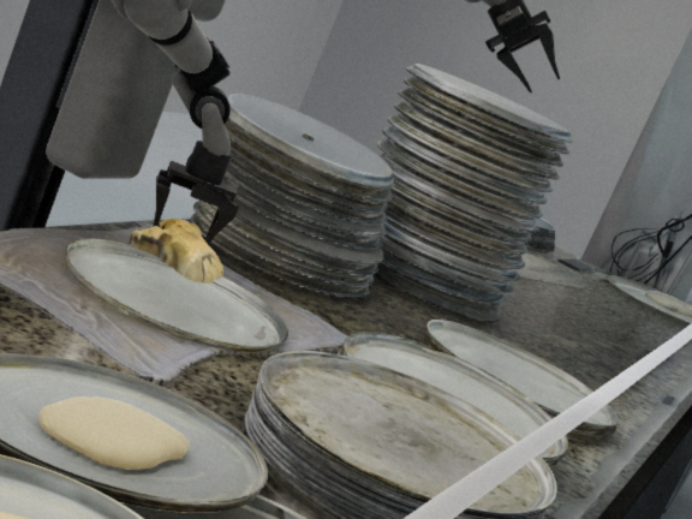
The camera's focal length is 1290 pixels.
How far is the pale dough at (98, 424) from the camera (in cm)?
131.0
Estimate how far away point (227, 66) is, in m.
1.82
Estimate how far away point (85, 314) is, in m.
1.70
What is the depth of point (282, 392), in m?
1.51
